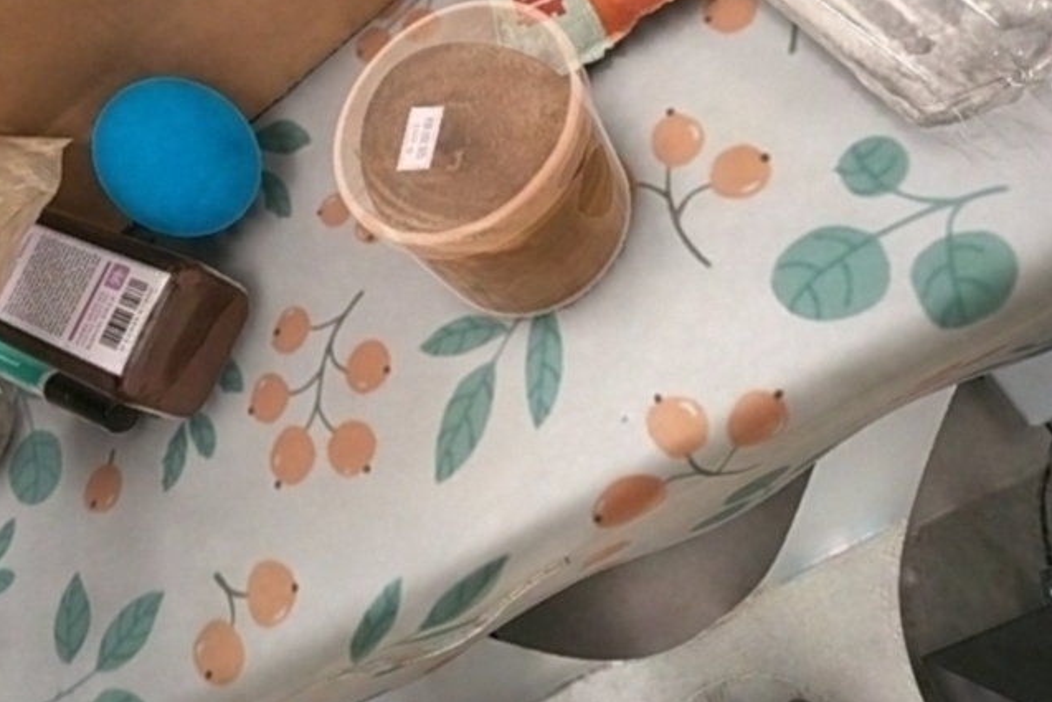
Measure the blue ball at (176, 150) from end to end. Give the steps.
True size: about 5.9 cm
Endpoints: (176, 79), (176, 235)
Size in pixels = 235 - 79 = 156 px
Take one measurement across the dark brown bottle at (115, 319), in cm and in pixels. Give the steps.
True size: about 5.9 cm
Endpoints: (84, 383), (153, 244)
Size in pixels = sqrt((153 - 84)^2 + (383 - 244)^2) = 155 px
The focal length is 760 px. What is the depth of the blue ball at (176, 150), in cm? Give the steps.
Distance from the camera = focal length * true size / size in pixels = 760 * 5.9 / 156 = 28.7 cm
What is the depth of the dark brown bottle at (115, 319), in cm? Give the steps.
Distance from the camera = focal length * true size / size in pixels = 760 * 5.9 / 155 = 28.9 cm
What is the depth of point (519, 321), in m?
0.275
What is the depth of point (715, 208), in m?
0.259
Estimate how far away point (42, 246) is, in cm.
31.3
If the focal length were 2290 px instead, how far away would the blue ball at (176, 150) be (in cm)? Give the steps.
Distance from the camera = focal length * true size / size in pixels = 2290 * 5.9 / 156 = 86.6 cm
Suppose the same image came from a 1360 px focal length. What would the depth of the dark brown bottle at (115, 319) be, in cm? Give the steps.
Distance from the camera = focal length * true size / size in pixels = 1360 * 5.9 / 155 = 51.8 cm
